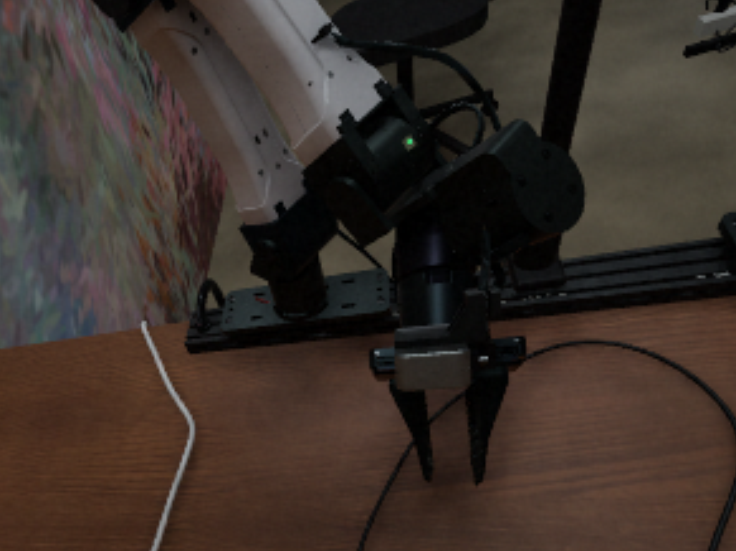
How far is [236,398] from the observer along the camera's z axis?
0.583m

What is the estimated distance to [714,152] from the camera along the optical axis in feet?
6.633

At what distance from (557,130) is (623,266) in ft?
0.579

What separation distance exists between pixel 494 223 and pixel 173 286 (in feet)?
4.621

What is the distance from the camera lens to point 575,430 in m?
0.525

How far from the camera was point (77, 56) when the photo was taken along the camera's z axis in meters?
1.239

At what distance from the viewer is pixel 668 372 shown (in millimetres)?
566

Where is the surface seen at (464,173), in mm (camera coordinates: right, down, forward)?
(47, -55, 378)

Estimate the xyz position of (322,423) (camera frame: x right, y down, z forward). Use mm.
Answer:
(-55, 164, 548)

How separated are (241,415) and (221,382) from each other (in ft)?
0.203

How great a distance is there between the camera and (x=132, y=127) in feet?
4.885

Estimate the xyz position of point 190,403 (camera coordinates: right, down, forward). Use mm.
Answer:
(-221, 157, 583)

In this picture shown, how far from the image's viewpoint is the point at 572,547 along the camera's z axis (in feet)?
1.457

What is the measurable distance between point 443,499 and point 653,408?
0.648ft

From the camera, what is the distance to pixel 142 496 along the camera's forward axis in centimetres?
48.8

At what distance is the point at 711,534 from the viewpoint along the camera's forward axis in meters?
0.452
